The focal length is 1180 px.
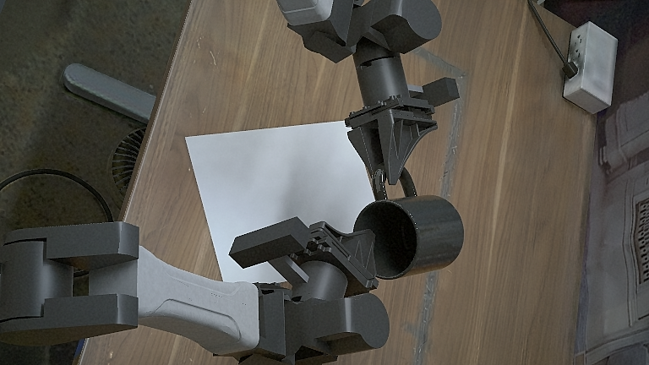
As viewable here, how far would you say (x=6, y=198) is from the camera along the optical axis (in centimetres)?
234.0

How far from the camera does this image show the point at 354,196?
5.545ft

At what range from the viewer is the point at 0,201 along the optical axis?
2331mm

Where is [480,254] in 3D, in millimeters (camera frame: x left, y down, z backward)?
(-236, 109, -1786)

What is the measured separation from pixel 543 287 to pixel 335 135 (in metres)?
0.417

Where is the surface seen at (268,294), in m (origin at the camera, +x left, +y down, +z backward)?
(0.056, 0.112, -1.180)

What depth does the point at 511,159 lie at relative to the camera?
1.885 m

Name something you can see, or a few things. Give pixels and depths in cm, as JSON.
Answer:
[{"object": "black mug", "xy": [418, 232], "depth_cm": 131.4}, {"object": "white power strip", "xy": [579, 68], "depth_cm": 198.2}]

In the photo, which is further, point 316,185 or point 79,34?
point 79,34

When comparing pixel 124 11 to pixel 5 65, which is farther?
pixel 124 11

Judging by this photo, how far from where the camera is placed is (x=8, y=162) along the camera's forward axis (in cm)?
236.7

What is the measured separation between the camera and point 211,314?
109.3cm

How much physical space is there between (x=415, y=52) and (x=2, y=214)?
3.115 feet

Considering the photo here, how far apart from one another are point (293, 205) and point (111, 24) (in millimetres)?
1123

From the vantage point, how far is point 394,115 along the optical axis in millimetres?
1368

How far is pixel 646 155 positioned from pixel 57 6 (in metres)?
1.321

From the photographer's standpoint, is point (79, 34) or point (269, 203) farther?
point (79, 34)

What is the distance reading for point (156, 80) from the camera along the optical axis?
261.3cm
